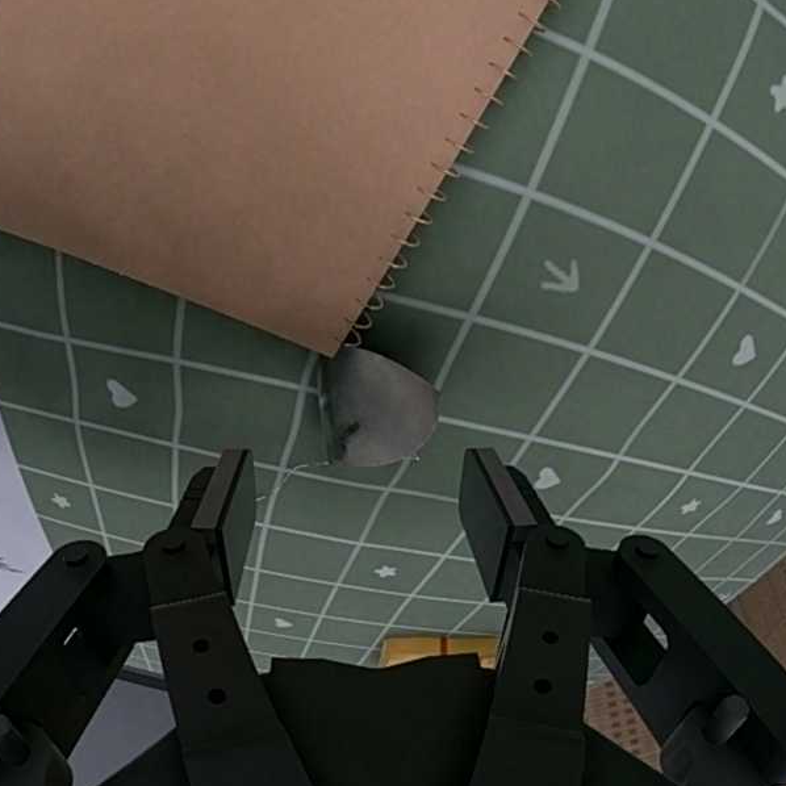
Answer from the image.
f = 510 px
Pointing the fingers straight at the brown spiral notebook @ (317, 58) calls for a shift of one centimetre to the left and eleven centimetres up.
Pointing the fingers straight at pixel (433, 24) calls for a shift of two centimetres to the right and twelve centimetres up.
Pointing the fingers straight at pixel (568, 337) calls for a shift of eight centimetres to the right and three centimetres up.
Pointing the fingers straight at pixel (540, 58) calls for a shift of five centimetres to the right and eleven centimetres up.
